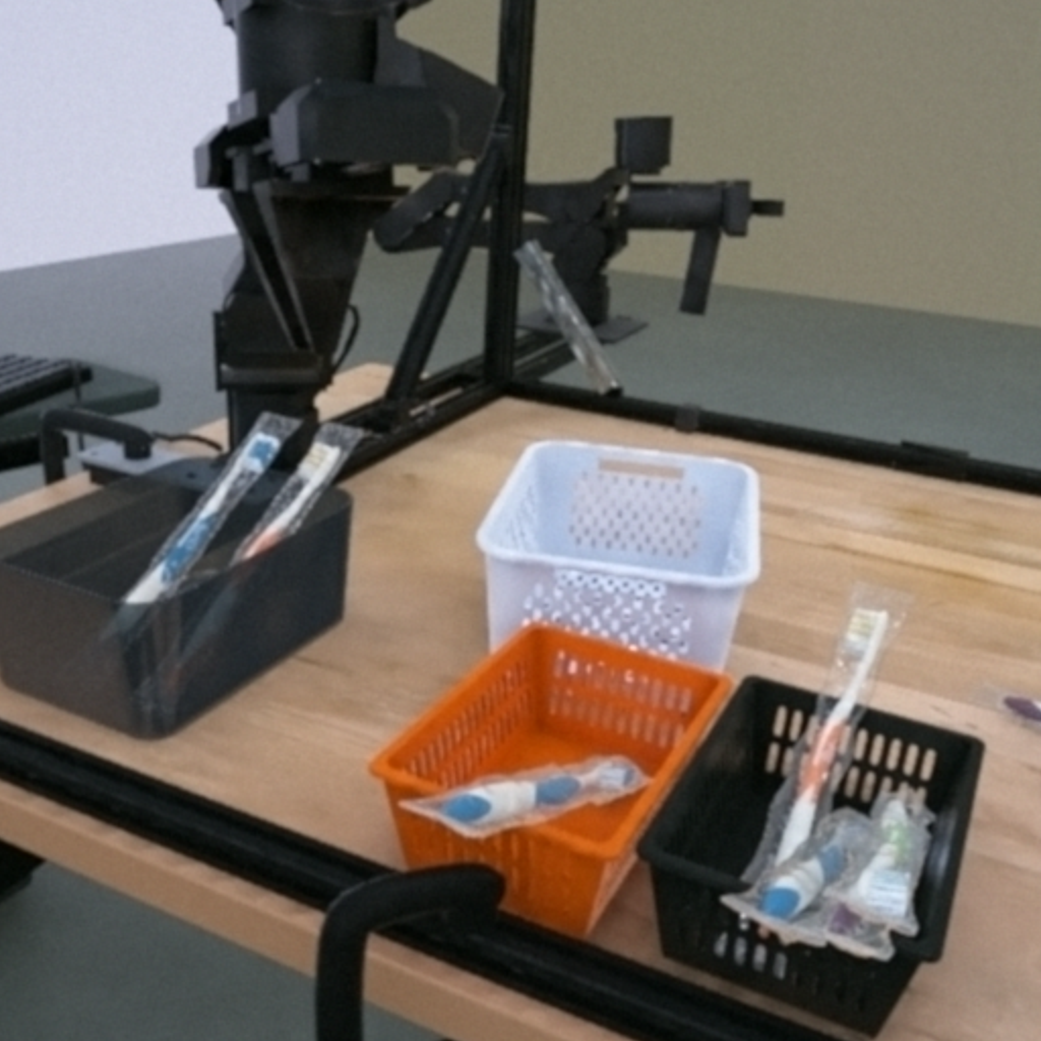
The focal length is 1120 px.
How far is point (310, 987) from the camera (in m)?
1.398
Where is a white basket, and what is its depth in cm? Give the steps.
Position in the image: (710, 586)
Opposite edges: (478, 543), (758, 566)
Span in the image = sqrt((758 - 478)**2 + (566 - 543)**2) = 281 px
True span ~ 14.8 cm
Distance from the camera = focal length * true span / span in the image = 1120 * 14.8 / 281 = 59.0 cm
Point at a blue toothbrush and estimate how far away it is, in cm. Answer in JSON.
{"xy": [267, 438], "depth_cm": 69.6}
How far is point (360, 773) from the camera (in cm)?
55.0
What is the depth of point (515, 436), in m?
1.057
